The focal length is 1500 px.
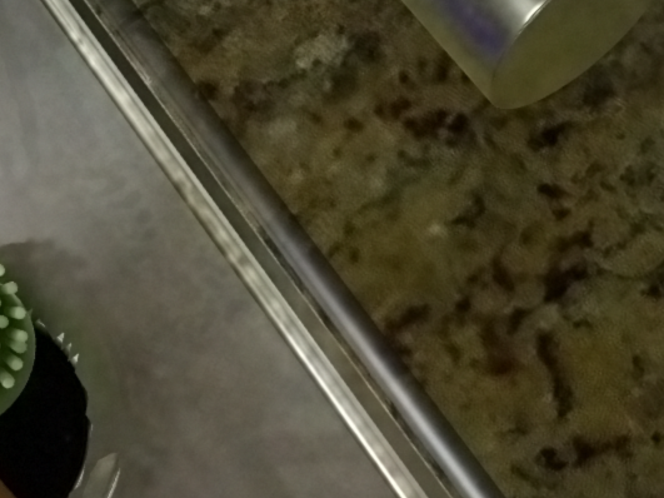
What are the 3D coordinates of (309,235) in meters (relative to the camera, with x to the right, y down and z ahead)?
(-0.005, -0.003, 0.360)

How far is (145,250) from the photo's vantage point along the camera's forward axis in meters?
0.533

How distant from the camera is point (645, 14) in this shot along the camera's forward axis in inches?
14.33

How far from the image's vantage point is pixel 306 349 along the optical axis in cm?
50.9

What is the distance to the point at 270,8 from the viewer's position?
1.244 feet

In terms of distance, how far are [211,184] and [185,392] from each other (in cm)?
14.6

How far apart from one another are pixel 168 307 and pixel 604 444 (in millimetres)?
226

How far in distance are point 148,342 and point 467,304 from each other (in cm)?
20.0

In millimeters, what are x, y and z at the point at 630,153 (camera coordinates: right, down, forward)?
(71, -23, 354)

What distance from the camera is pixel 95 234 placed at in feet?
1.766

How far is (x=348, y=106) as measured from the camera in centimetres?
36.8

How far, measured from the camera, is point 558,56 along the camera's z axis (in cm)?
30.3

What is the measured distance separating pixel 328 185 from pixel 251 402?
0.165 metres

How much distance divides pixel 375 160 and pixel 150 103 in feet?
0.229

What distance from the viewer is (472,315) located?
34.8 centimetres

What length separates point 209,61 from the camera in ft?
1.237

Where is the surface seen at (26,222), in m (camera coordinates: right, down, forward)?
(-0.110, -0.010, 0.546)
